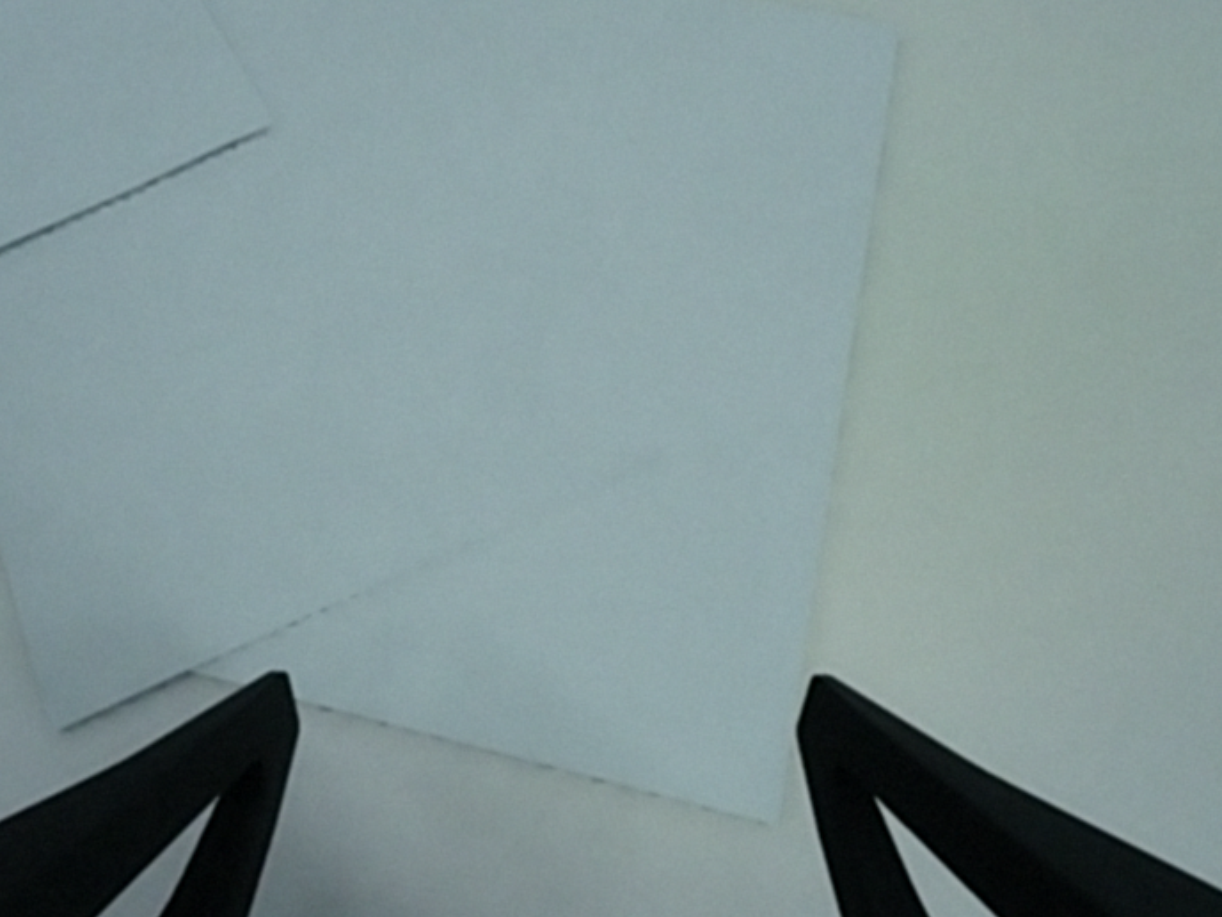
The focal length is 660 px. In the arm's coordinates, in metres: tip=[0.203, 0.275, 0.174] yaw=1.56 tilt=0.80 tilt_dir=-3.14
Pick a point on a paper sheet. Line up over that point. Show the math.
Paper sheet: pixel (352, 418)
Going straight down, the gripper lands at: (547, 707)
Gap right in the picture ≈ -0.065 m
Gap up in the picture ≈ 0.090 m
Picture right, in the arm's axes = (cos(yaw), sin(yaw)) = (cos(1.56), sin(1.56)) = (0.011, 1.000)
Picture up, in the arm's axes = (-sin(yaw), cos(yaw)) = (-1.000, 0.011)
Move = gap right · picture right + gap up · picture up = -0.065 · (0.011, 1.000) + 0.090 · (-1.000, 0.011) = (-0.091, -0.064) m
Target = tip + move = (0.203, 0.275) + (-0.091, -0.064) = (0.112, 0.211) m
Distance to move = √((-0.091)² + (-0.064)²) = 0.111 m
Lined up before moving (within 0.02 m)? 0.111 ≥ 0.02, so no
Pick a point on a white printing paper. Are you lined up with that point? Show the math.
White printing paper: pixel (698, 185)
Going straight down, the gripper lands at: (547, 707)
Gap right in the picture ≈ 0.051 m
Gap up in the picture ≈ 0.184 m
Picture right, in the arm's axes = (cos(yaw), sin(yaw)) = (cos(1.56), sin(1.56)) = (0.011, 1.000)
Picture up, in the arm's axes = (-sin(yaw), cos(yaw)) = (-1.000, 0.011)
Move = gap right · picture right + gap up · picture up = 0.051 · (0.011, 1.000) + 0.184 · (-1.000, 0.011) = (-0.183, 0.053) m
Target = tip + move = (0.203, 0.275) + (-0.183, 0.053) = (0.020, 0.328) m
Distance to move = √((-0.183)² + 0.053²) = 0.191 m
Lined up (within 0.02 m)? 0.191 ≥ 0.02, so no
